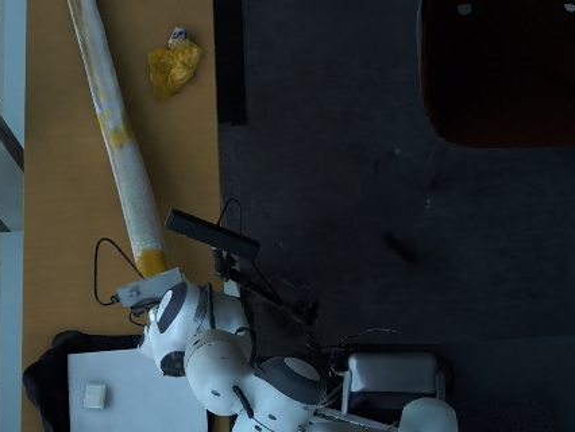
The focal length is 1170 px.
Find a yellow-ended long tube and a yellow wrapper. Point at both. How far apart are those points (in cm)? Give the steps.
Yellow-ended long tube: at (103, 78), depth: about 272.8 cm
Yellow wrapper: at (177, 60), depth: about 279.2 cm
Gap across the image: about 17.8 cm
Depth gap = 279.2 - 272.8 = 6.4 cm
Distance = sqrt(gap across the image^2 + depth gap^2) = sqrt(17.8^2 + 6.4^2) = 18.9 cm
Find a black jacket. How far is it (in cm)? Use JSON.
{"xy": [43, 375], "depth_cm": 256.0}
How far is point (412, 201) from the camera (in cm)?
343.9
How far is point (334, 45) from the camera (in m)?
3.598
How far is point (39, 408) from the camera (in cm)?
253.9
